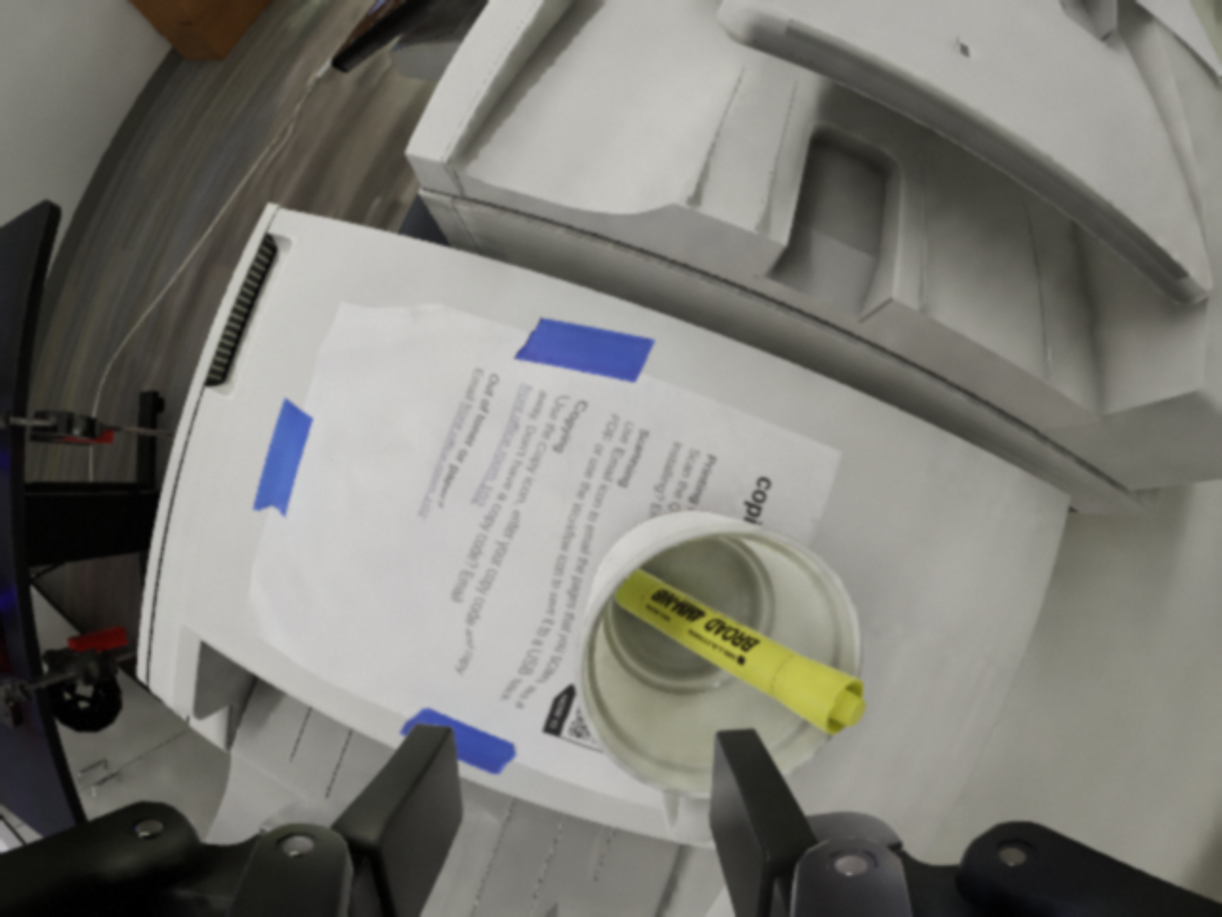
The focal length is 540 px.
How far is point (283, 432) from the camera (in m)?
0.266
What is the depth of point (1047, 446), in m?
0.249
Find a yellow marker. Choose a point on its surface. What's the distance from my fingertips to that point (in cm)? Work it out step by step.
Where the fingertips would meet: at (585, 777), depth ≈ 8.9 cm
Yellow marker: at (741, 658), depth ≈ 16.5 cm
Forward = object depth − fingertip depth = 16.5 − 8.9 = 7.6 cm
Right of the fingertips ≈ 4.7 cm
Down from the fingertips ≈ 0.6 cm
Distance = √(forward² + right² + down²) = √(7.6² + 4.7² + 0.6²) = 9.0 cm
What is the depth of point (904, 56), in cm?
13.0
